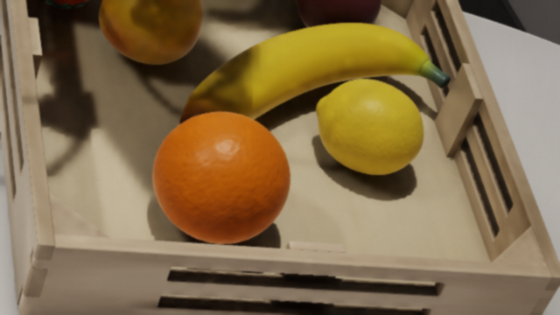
| the yellow banana seen at (285, 64) z-depth (cm) | 99 |
| the spot at (422, 198) z-depth (cm) | 99 |
| the yellow lemon seen at (387, 132) z-depth (cm) | 96 |
| the spot at (554, 22) depth estimate (cm) | 238 |
| dist the yellow lemon seen at (387, 132) to the yellow banana seen at (285, 64) (cm) | 8 |
| the large orange fruit seen at (220, 198) camera range (cm) | 87 |
| the spot at (427, 30) range from camera (cm) | 109 |
